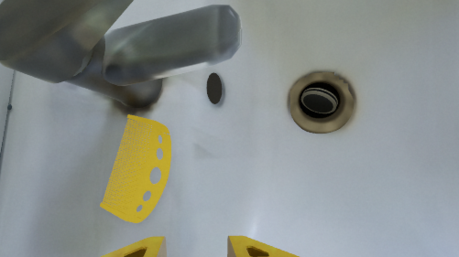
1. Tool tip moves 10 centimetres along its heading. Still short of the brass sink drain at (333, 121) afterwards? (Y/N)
Y.
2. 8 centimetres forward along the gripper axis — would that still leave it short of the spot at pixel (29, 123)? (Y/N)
Y.
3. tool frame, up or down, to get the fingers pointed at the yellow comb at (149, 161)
down
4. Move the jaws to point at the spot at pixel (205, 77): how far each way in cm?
right 1.0, up 0.6
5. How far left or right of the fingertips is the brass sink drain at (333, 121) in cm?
right 14.9
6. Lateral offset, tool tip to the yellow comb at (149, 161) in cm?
left 3.9
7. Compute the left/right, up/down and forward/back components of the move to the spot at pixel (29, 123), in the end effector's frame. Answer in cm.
left 13.3, down 1.9, forward 14.4
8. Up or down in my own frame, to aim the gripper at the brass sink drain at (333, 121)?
down
